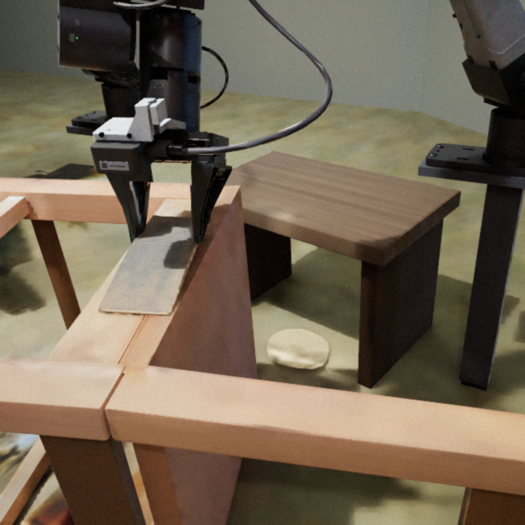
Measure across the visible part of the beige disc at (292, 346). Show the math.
Actual size ~ 10.7 cm
Edges: (268, 342), (328, 353)
Size in the image = sqrt((328 - 268)**2 + (353 - 342)**2) = 61 px
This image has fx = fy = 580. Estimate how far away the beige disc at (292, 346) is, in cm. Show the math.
Distance = focal length * actual size / size in the image = 580 * 10.7 / 61 = 101.7 cm
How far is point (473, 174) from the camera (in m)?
0.72
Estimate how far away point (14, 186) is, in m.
0.73
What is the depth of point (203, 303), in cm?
56.6
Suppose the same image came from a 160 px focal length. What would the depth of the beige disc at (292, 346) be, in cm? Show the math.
Distance = focal length * actual size / size in the image = 160 * 10.7 / 61 = 28.1 cm
